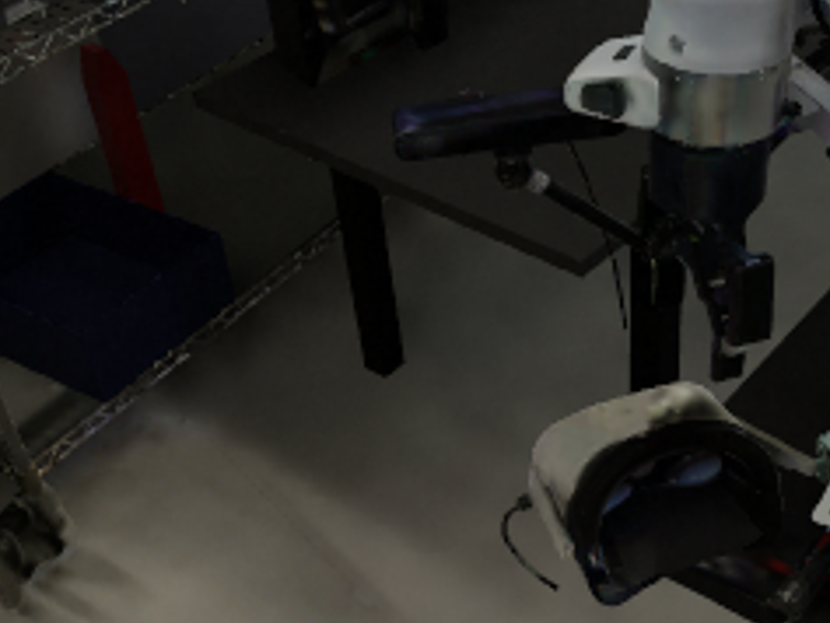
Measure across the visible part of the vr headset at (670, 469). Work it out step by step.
Physical size ≈ 13.5 cm
Edge pixels: (639, 392), (706, 559)
Size in pixels = √((706 - 639)² + (559 - 392)²) = 180 px
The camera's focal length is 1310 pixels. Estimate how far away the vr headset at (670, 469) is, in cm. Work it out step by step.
Depth = focal length · physical size / size in pixels = 1310 · 13.5 / 180 = 98.2 cm
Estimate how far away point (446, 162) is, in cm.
163.6
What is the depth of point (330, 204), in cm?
240.2
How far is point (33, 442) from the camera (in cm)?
194.4
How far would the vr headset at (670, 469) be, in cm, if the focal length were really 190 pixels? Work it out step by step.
Depth = focal length · physical size / size in pixels = 190 · 13.5 / 180 = 14.2 cm
